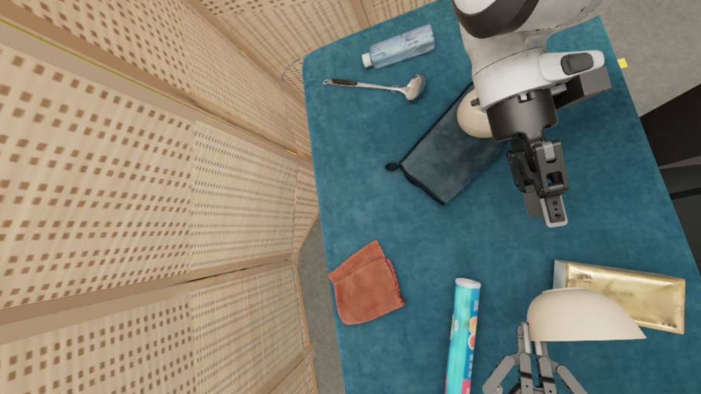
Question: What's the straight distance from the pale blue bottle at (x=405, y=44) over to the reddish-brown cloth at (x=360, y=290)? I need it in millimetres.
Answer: 619

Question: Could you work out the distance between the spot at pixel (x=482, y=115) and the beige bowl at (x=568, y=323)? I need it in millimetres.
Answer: 408

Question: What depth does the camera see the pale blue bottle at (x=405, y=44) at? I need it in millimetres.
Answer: 667

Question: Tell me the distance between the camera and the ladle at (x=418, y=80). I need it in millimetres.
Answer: 686

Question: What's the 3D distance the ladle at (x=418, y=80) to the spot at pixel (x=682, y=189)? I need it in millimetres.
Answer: 938

